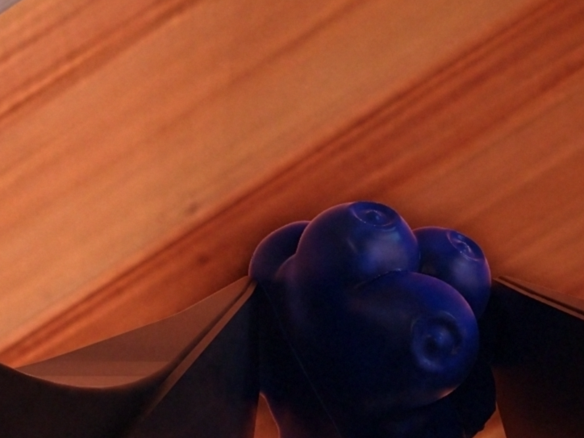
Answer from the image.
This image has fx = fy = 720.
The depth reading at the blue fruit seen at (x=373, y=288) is 9.2 cm.
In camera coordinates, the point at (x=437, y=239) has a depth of 10.1 cm.
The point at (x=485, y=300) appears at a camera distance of 10.2 cm.
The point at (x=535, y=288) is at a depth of 10.1 cm.
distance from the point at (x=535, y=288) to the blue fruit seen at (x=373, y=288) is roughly 2.6 cm
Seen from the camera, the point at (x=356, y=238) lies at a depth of 9.4 cm.
